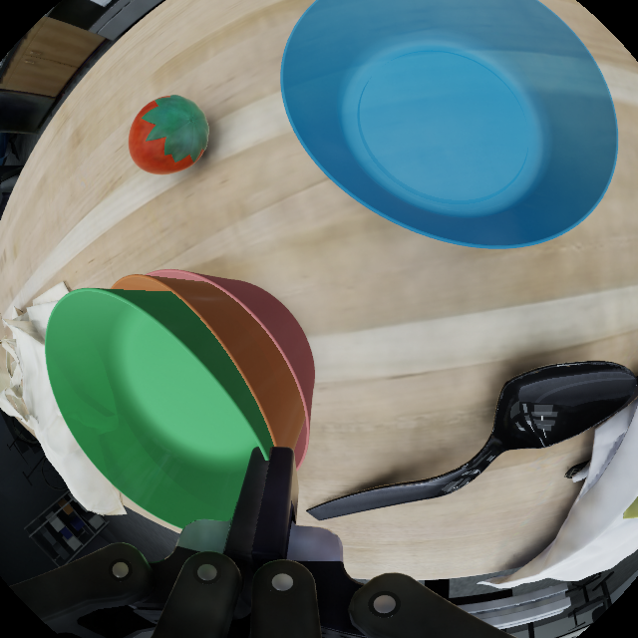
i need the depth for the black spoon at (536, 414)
11.7 centimeters
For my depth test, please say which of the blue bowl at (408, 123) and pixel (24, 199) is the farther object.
Pixel (24, 199)
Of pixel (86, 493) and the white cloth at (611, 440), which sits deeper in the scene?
Pixel (86, 493)
